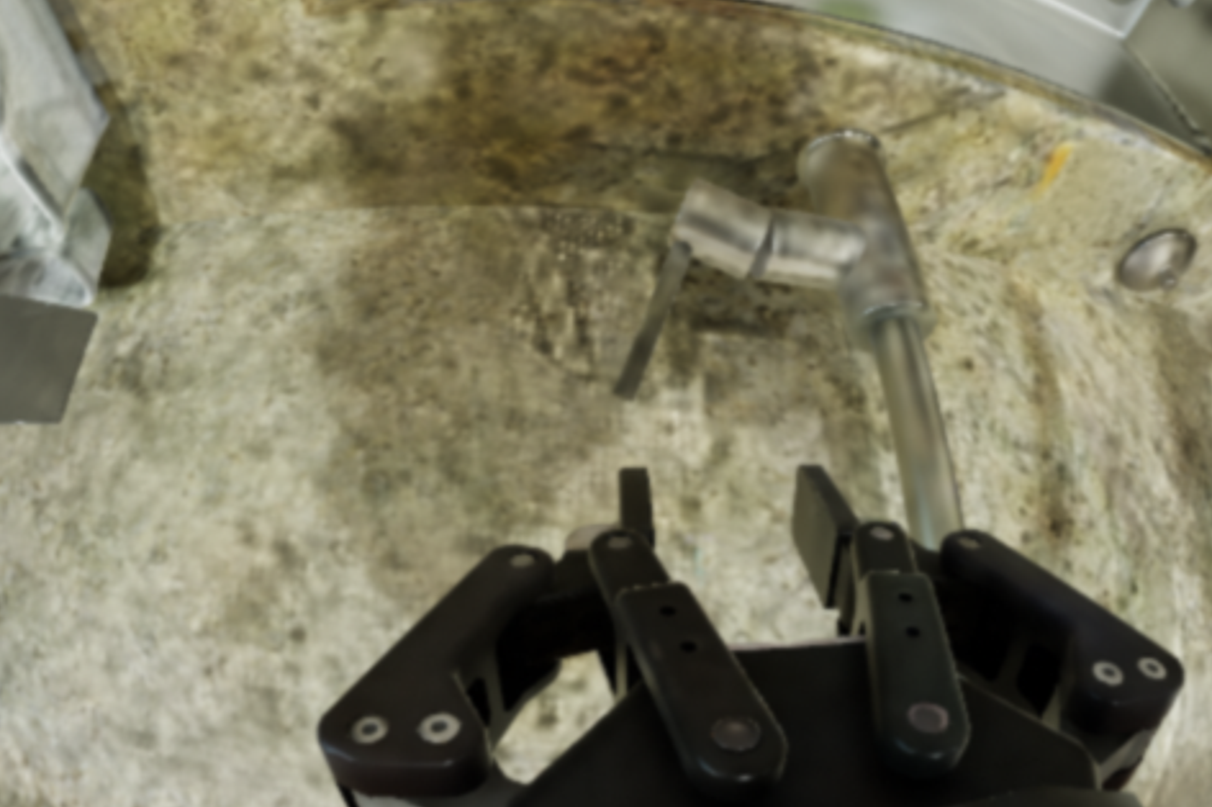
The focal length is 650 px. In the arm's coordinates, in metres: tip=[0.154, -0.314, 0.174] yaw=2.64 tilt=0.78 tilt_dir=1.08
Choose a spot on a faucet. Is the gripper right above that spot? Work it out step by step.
Faucet: pixel (797, 250)
Spot straight below the gripper: (668, 63)
Error right in the picture ~ 0.048 m
Error up in the picture ~ -0.036 m
Picture right, in the arm's axes = (cos(yaw), sin(yaw)) = (cos(2.64), sin(2.64)) = (-0.877, 0.481)
Picture up, in the arm's axes = (-sin(yaw), cos(yaw)) = (-0.481, -0.877)
Move = error right * picture right + error up * picture up = 0.048 * (-0.877, 0.481) + (-0.036) * (-0.481, -0.877) = (-0.025, 0.055) m
Goal = tip + move = (0.154, -0.314) + (-0.025, 0.055) = (0.129, -0.259) m
Length of the move = sqrt((-0.025)**2 + 0.055**2) = 0.060 m
Lined up (within 0.02 m)? 0.060 >= 0.02, so no
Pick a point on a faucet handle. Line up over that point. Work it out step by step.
Faucet handle: pixel (735, 230)
Spot straight below the gripper: (668, 63)
Error right in the picture ~ 0.022 m
Error up in the picture ~ -0.030 m
Picture right, in the arm's axes = (cos(yaw), sin(yaw)) = (cos(2.64), sin(2.64)) = (-0.877, 0.481)
Picture up, in the arm's axes = (-sin(yaw), cos(yaw)) = (-0.481, -0.877)
Move = error right * picture right + error up * picture up = 0.022 * (-0.877, 0.481) + (-0.030) * (-0.481, -0.877) = (-0.005, 0.037) m
Goal = tip + move = (0.154, -0.314) + (-0.005, 0.037) = (0.149, -0.277) m
Length of the move = sqrt((-0.005)**2 + 0.037**2) = 0.037 m
Lined up to begin with (within 0.02 m)? 0.037 >= 0.02, so no
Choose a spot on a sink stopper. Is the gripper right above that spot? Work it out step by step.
Sink stopper: pixel (1136, 273)
Spot straight below the gripper: (668, 63)
Error right in the picture ~ 0.337 m
Error up in the picture ~ -0.106 m
Picture right, in the arm's axes = (cos(yaw), sin(yaw)) = (cos(2.64), sin(2.64)) = (-0.877, 0.481)
Picture up, in the arm's axes = (-sin(yaw), cos(yaw)) = (-0.481, -0.877)
Move = error right * picture right + error up * picture up = 0.337 * (-0.877, 0.481) + (-0.106) * (-0.481, -0.877) = (-0.245, 0.255) m
Goal = tip + move = (0.154, -0.314) + (-0.245, 0.255) = (-0.091, -0.059) m
Length of the move = sqrt((-0.245)**2 + 0.255**2) = 0.354 m
Lined up (within 0.02 m)? 0.354 >= 0.02, so no
